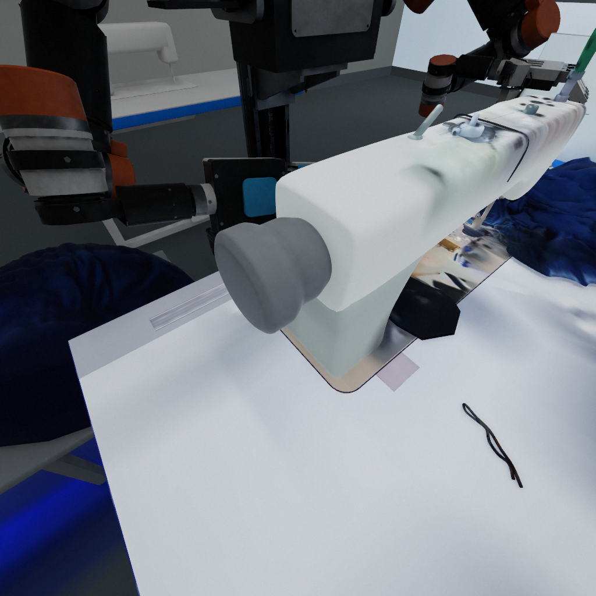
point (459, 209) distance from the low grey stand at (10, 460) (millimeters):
925
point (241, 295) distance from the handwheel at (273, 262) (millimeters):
53
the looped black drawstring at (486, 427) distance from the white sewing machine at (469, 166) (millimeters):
272
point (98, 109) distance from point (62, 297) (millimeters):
345
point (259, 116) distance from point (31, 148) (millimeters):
798
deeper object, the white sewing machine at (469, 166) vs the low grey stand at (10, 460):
low grey stand
